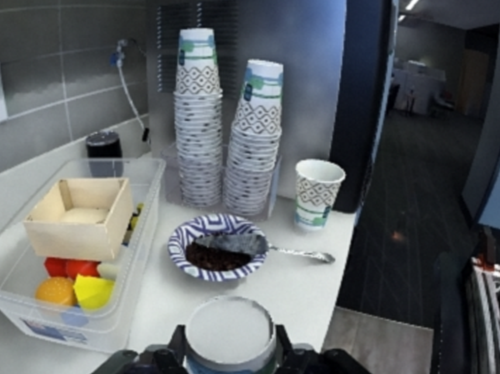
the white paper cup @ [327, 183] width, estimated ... 71 mm
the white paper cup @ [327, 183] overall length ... 131 mm
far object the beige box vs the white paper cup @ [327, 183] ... the white paper cup
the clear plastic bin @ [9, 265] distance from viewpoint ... 278 mm
